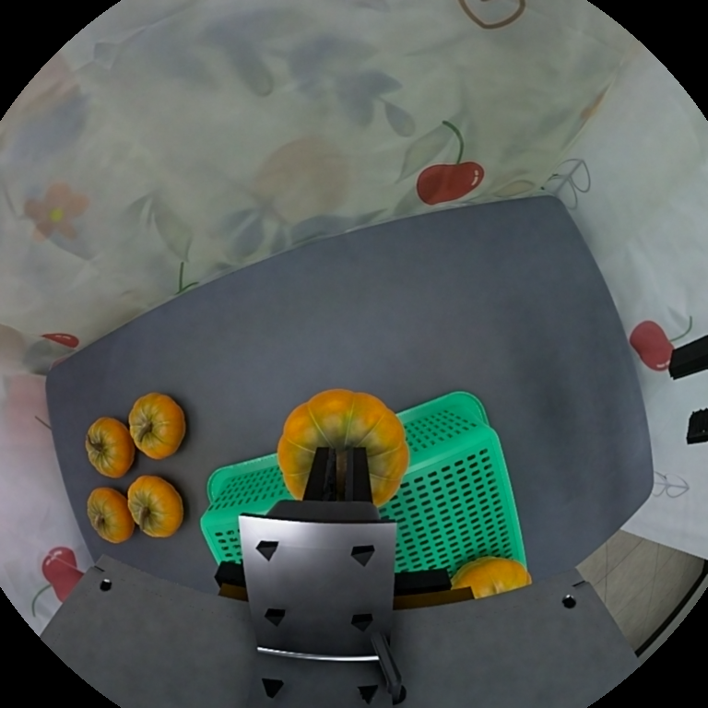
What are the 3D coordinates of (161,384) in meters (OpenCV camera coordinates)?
(-0.252, 0.040, 0.324)

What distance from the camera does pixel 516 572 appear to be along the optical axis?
0.16 metres

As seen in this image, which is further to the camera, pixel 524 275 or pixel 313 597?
pixel 524 275

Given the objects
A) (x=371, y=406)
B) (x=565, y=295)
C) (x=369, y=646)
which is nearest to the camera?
(x=369, y=646)

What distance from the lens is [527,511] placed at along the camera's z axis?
0.992 ft

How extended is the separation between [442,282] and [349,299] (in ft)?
0.40

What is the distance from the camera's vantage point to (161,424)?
0.887 feet

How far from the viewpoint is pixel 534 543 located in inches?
11.55

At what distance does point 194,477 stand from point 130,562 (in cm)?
22.7

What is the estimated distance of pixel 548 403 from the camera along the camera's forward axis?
327 millimetres

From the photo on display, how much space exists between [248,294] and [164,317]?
0.13 m

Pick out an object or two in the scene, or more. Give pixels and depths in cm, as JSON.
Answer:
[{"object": "green plastic basket", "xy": [461, 407], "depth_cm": 30.6}, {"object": "orange pumpkin", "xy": [108, 501], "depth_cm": 25.1}]

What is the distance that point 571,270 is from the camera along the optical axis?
362 millimetres

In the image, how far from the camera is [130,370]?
0.33 meters

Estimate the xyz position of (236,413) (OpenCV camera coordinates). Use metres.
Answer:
(-0.139, 0.070, 0.321)

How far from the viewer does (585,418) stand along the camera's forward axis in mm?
323

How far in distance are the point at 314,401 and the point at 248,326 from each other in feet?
0.69

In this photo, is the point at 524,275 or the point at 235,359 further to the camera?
the point at 524,275
